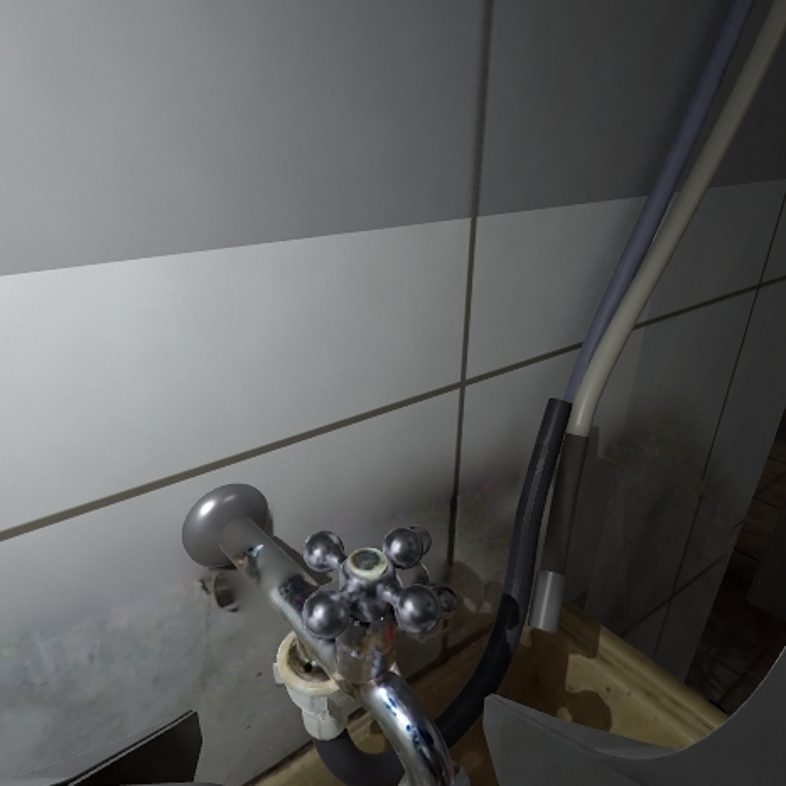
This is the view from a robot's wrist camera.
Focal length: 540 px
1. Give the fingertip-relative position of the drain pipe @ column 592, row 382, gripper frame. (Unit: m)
right by 0.183, up by 0.003 and forward by 0.255
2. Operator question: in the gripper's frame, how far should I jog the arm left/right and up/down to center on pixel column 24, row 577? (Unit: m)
left by 0.144 and down by 0.036
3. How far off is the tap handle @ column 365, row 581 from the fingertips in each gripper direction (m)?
right by 0.009, up by 0.003 and forward by 0.049
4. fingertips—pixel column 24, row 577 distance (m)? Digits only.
0.180
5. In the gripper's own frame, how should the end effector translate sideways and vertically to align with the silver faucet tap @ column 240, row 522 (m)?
left by 0.051 and down by 0.033
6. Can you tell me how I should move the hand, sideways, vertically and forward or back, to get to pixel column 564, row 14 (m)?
right by 0.132, up by 0.225 and forward by 0.259
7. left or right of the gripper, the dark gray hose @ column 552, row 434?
right
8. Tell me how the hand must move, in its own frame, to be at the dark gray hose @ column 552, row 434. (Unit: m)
right by 0.154, down by 0.032 and forward by 0.243
